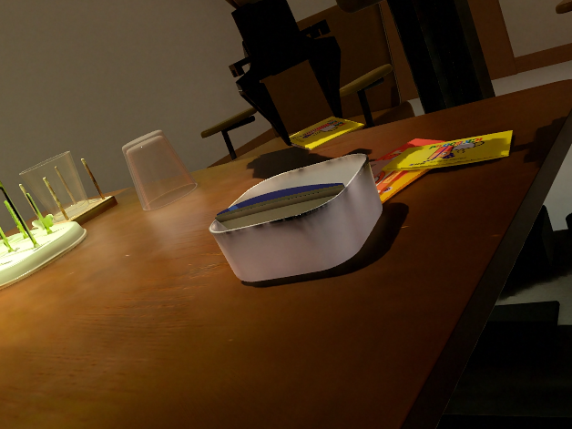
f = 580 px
the depth at the spot at (x=164, y=266)? Measure in millimeters.
Roughly 609 mm.
Do you think the clear cup at pixel (x=150, y=176) or the white dish at pixel (x=341, y=227) is closer to the camera?
The white dish.
depth check: the wooden peg holder at pixel (x=92, y=211) vs the yellow printed paper at pixel (x=301, y=139), which is farther
The wooden peg holder.
Pick the nearer of the spot at (x=261, y=226) and the spot at (x=317, y=57).
The spot at (x=261, y=226).
distance from camera to the spot at (x=491, y=367)? Measure in millimeters.
Roughly 873 mm.
Is the spot at (x=85, y=209) nearer to the point the photo was taken from than the spot at (x=430, y=215)? Answer yes or no.
No.
